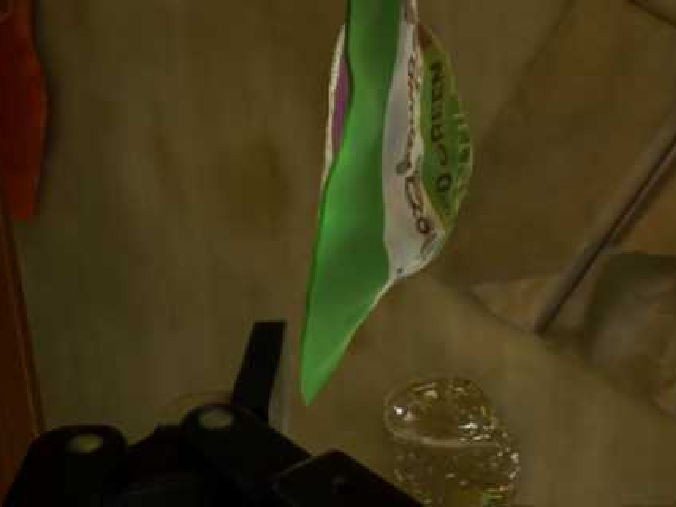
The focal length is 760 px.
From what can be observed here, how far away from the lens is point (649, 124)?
1.208ft

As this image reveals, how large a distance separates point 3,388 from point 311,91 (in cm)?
20.7

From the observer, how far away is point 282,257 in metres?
0.424

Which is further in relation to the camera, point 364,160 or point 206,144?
point 206,144

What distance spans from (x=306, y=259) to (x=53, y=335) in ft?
0.544

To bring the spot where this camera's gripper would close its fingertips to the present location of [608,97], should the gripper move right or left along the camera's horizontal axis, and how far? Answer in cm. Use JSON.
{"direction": "right", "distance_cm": 10.1}

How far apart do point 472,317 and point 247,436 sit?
31.2 centimetres

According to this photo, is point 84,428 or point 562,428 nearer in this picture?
point 84,428

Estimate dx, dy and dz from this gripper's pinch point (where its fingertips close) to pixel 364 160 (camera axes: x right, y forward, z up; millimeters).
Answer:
(-25, 39, 46)

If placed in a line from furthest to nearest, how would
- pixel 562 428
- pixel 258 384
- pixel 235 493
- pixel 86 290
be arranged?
pixel 86 290 > pixel 562 428 > pixel 258 384 > pixel 235 493

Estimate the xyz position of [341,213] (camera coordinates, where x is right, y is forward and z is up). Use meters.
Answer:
(0.001, 0.203, 0.011)

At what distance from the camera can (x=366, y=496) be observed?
0.092 m

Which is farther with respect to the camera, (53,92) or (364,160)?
(53,92)

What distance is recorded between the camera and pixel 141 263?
1.444 feet

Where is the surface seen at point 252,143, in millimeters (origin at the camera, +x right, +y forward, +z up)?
(-46, 412, 60)

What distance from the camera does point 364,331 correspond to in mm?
425

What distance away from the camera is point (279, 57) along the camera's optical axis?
1.310 ft

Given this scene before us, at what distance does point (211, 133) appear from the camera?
1.362ft

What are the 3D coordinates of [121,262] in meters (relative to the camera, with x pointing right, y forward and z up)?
(-0.126, 0.442, -0.005)

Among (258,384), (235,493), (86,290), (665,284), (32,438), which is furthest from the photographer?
(86,290)

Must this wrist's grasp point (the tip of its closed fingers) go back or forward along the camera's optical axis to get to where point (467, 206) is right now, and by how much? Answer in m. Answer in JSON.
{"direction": "forward", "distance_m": 0.222}

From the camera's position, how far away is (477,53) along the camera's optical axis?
381mm

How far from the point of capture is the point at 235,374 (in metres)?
0.445

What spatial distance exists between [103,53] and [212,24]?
64 mm

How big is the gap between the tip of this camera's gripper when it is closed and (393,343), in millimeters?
250

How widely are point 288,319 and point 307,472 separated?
33.6cm

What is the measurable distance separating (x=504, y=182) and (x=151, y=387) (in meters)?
0.239
